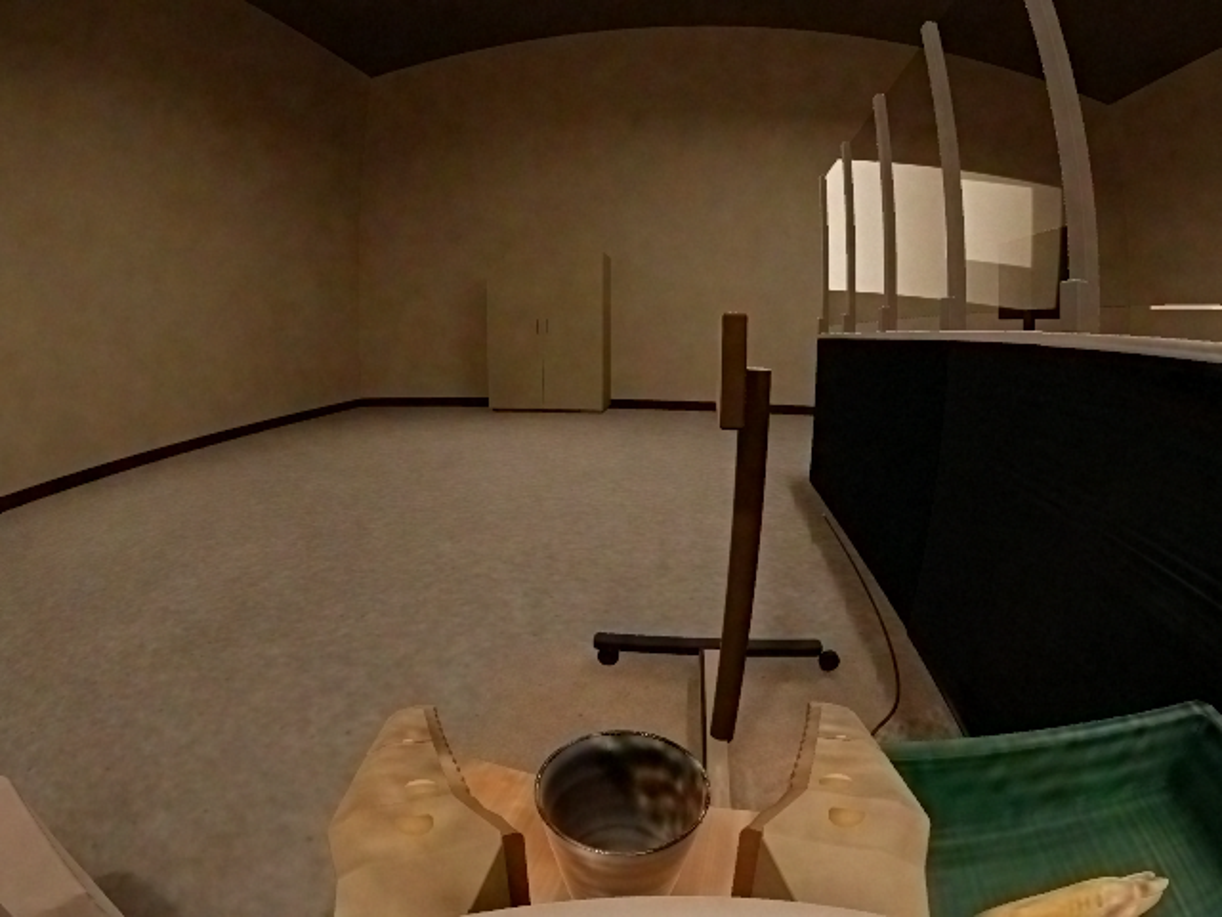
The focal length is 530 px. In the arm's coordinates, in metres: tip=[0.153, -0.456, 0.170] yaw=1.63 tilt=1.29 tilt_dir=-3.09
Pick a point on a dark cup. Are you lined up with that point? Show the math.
Dark cup: at (629, 833)
Spot straight below the gripper: (619, 888)
Gap right in the picture ≈ 0.006 m
Gap up in the picture ≈ 0.058 m
Picture right, in the arm's axes = (cos(yaw), sin(yaw)) = (cos(1.63), sin(1.63)) = (-0.059, 0.998)
Picture up, in the arm's axes = (-sin(yaw), cos(yaw)) = (-0.998, -0.059)
Move = gap right × picture right + gap up × picture up = 0.006 × (-0.059, 0.998) + 0.058 × (-0.998, -0.059) = (-0.058, 0.003) m
Target = tip + move = (0.153, -0.456) + (-0.058, 0.003) = (0.095, -0.453) m
Distance to move = √((-0.058)² + 0.003²) = 0.058 m
Lined up (within 0.02 m)? 0.058 ≥ 0.02, so no
